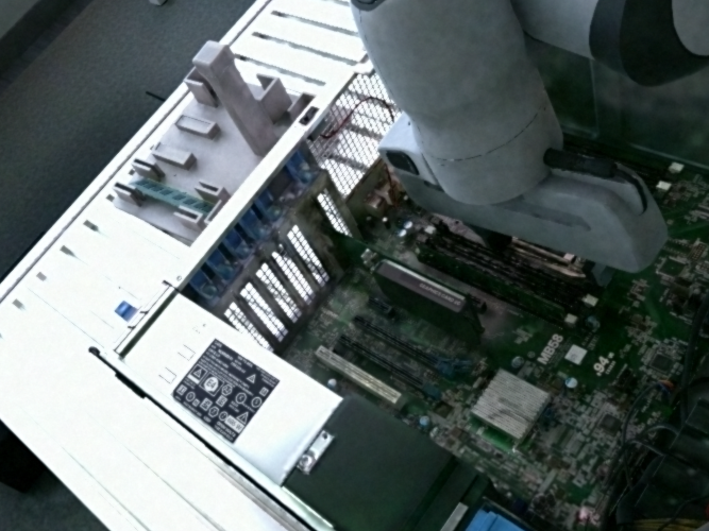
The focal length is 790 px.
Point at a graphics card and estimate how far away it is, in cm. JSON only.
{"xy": [433, 308], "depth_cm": 59.1}
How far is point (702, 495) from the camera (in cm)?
44.0
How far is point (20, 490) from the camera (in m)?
1.704
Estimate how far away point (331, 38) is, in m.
0.932
